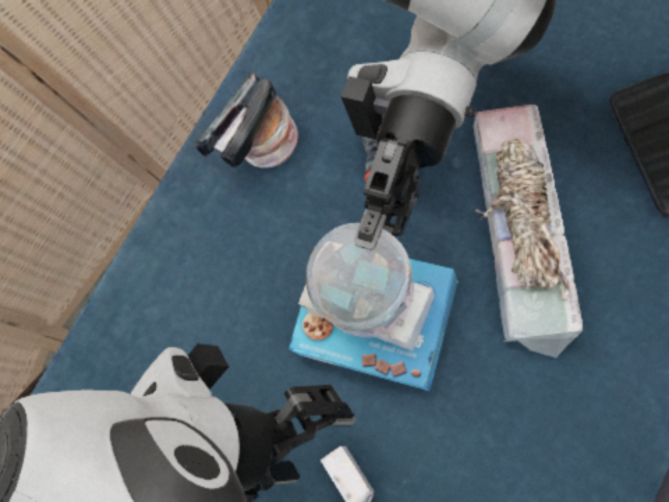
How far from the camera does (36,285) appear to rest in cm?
154.1

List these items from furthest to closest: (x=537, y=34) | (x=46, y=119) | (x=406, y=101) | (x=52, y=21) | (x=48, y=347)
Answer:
(x=48, y=347)
(x=46, y=119)
(x=52, y=21)
(x=406, y=101)
(x=537, y=34)

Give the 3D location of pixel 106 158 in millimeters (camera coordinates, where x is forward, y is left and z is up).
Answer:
(1511, 526, 214)

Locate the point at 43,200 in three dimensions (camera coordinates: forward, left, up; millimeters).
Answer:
(1418, 633, 111)

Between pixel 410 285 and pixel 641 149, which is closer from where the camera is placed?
pixel 410 285

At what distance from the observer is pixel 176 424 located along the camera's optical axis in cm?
44.9

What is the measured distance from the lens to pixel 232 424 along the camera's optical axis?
0.53 m

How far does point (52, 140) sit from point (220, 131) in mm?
670

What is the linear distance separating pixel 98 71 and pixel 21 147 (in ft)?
0.71

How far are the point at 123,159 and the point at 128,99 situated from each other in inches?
6.34

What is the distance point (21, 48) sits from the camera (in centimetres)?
117.4

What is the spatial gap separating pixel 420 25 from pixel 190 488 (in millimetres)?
535

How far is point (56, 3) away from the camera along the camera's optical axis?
3.860 feet

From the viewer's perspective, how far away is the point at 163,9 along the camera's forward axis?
137.6 centimetres

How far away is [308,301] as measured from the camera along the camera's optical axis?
72.8 cm

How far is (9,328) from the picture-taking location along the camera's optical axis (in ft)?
5.03
